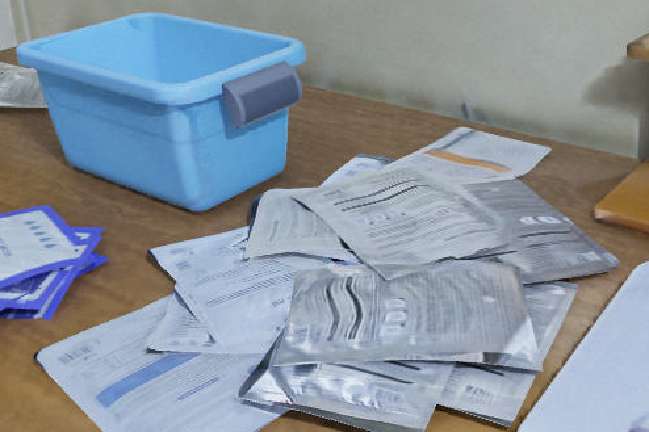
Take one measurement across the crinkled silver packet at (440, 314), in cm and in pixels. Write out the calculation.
True span ≈ 16.6 cm
Edges: (289, 311), (529, 316)
Span in the image = sqrt((529 - 289)^2 + (316 - 311)^2) = 240 px
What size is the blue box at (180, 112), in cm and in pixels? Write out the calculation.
True span ≈ 23.7 cm
Edges: (40, 85), (287, 133)
Span in the image = sqrt((287 - 40)^2 + (133 - 85)^2) = 252 px
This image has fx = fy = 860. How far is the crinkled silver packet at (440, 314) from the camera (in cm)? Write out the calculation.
Depth = focal length * true span / span in the image = 860 * 16.6 / 240 = 59.5 cm
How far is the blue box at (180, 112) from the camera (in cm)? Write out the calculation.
Depth = focal length * true span / span in the image = 860 * 23.7 / 252 = 80.9 cm
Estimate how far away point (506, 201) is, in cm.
74.8
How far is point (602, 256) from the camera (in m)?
0.675
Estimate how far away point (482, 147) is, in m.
0.880
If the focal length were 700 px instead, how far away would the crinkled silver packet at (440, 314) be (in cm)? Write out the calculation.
Depth = focal length * true span / span in the image = 700 * 16.6 / 240 = 48.4 cm
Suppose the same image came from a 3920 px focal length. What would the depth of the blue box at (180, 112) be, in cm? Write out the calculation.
Depth = focal length * true span / span in the image = 3920 * 23.7 / 252 = 368.7 cm
